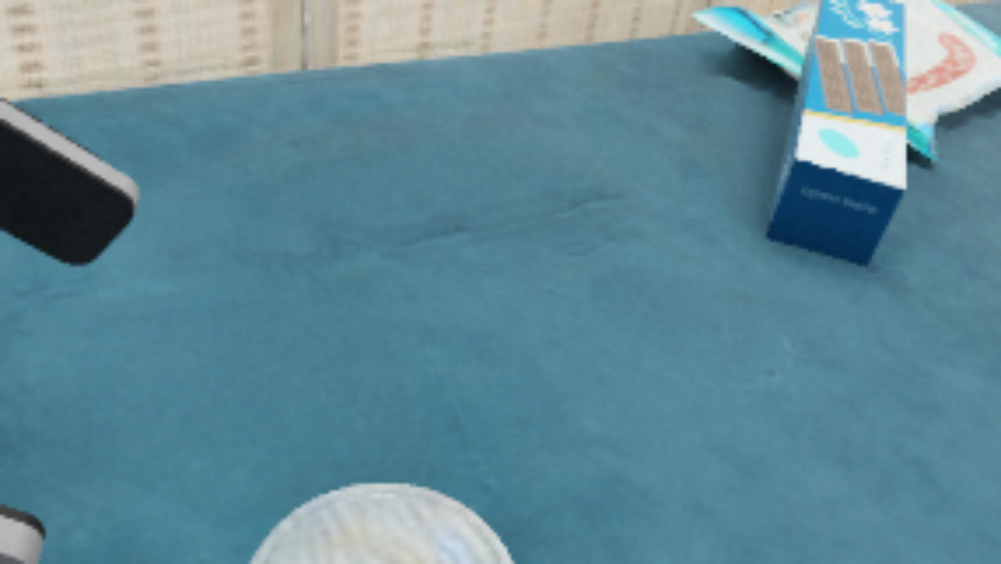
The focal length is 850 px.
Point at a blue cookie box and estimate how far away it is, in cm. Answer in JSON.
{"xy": [827, 208], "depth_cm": 38.7}
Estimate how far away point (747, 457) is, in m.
0.289
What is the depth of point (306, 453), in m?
0.257
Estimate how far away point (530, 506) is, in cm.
25.6
